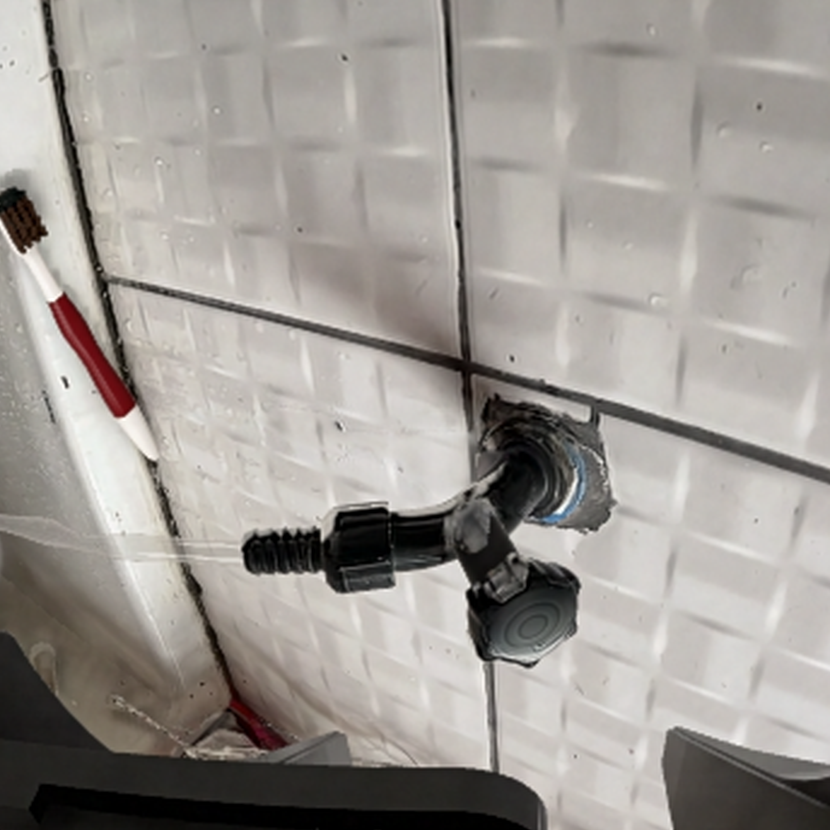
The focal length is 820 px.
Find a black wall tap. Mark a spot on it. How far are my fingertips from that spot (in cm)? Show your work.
Where the fingertips would meet: at (507, 749), depth ≈ 16.1 cm
Black wall tap: at (544, 488), depth ≈ 26.2 cm
Forward = object depth - fingertip depth = 26.2 - 16.1 = 10.1 cm
Right of the fingertips ≈ 1.5 cm
Down from the fingertips ≈ -5.3 cm
Total distance = sqrt(forward^2 + right^2 + down^2) = sqrt(10.1^2 + 1.5^2 + (-5.3)^2) = 11.5 cm
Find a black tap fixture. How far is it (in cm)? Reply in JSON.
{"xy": [527, 606], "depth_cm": 20.3}
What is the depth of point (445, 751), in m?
0.429
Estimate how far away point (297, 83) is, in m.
0.244
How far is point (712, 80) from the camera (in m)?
0.175
